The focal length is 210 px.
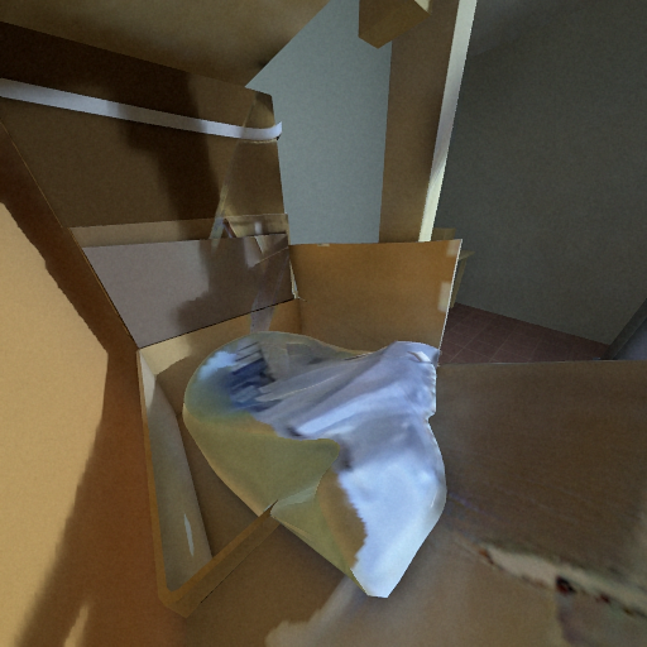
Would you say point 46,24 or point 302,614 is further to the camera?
point 46,24

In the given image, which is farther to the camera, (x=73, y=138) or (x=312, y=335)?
(x=312, y=335)

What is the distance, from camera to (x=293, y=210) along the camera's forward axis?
63.25 inches

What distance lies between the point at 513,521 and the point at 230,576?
0.122m

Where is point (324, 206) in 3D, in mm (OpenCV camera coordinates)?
(5, -969, 1763)

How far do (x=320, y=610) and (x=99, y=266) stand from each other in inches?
12.36

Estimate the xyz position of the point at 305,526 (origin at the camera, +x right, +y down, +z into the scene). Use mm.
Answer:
(-8, 89, 93)

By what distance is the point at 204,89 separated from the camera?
0.758ft

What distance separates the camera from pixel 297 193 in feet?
5.181

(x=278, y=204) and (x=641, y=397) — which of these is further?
(x=278, y=204)

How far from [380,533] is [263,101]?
1.359 feet

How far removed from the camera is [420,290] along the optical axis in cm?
19.7

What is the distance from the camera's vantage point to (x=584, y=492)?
73 millimetres

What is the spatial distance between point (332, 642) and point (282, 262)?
1.162 ft

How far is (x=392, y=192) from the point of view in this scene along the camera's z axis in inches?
7.80

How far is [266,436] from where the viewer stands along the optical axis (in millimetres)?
135

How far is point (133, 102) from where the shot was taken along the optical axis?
0.669 feet
